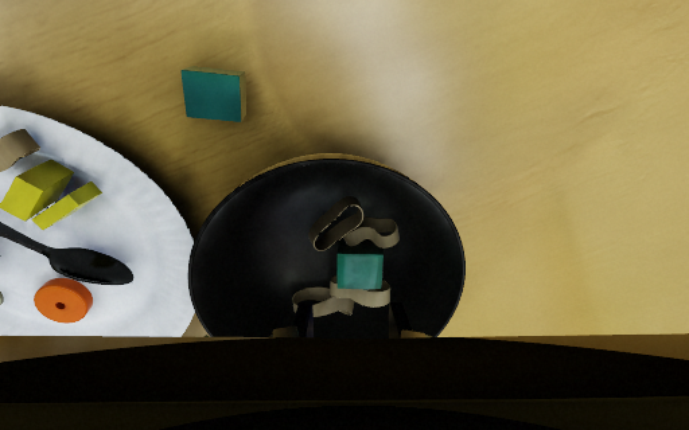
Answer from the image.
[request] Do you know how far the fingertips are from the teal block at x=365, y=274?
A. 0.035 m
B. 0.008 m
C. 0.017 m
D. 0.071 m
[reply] D
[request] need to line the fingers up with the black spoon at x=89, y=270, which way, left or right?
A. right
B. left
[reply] B
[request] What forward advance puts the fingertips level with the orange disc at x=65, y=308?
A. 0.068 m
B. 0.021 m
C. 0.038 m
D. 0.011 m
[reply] A
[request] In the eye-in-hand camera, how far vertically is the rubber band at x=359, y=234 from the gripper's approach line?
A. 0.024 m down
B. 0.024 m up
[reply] B
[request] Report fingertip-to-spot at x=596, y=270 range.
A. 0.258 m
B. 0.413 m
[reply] A
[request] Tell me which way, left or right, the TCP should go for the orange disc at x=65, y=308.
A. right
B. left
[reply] B
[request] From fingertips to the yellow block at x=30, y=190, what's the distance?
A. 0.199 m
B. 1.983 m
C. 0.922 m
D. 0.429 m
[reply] A
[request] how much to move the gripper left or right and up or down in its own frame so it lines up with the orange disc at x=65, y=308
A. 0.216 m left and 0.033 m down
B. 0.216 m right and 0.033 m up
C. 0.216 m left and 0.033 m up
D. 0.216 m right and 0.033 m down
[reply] A
